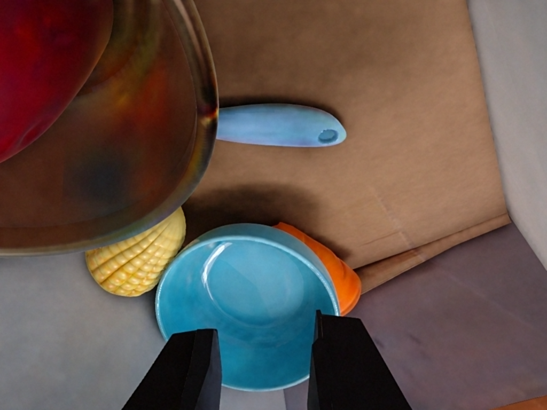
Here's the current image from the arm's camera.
camera distance difference pixel (88, 267) vs pixel (509, 25):
60 millimeters
camera distance difference pixel (325, 190) vs pixel (150, 110):
68 millimeters
depth of pixel (172, 381):
78 millimeters
